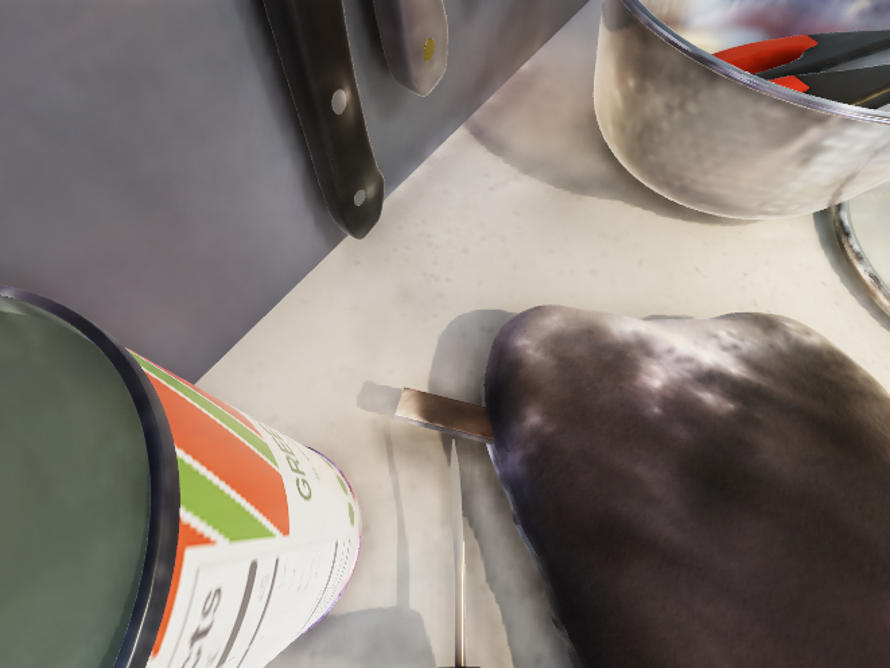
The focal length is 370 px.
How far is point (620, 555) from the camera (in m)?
0.106
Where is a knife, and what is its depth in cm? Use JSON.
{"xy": [315, 18], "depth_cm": 9.6}
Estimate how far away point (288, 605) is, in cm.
7.8
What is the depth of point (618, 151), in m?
0.194
